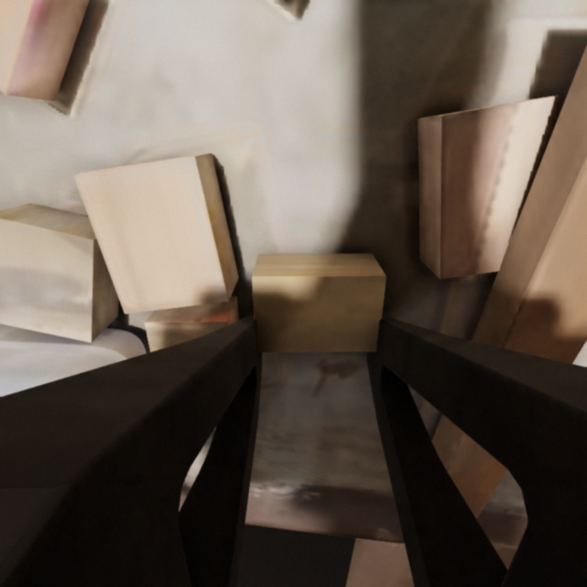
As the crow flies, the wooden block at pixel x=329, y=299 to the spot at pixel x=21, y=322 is 74 mm.
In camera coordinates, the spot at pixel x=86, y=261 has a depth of 79 mm.
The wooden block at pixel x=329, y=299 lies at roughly 81 mm from the camera.
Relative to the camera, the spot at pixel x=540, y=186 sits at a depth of 67 mm.
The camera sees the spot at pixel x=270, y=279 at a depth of 79 mm.
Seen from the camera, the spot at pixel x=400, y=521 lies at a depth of 71 mm.
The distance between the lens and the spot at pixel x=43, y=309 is 84 mm.
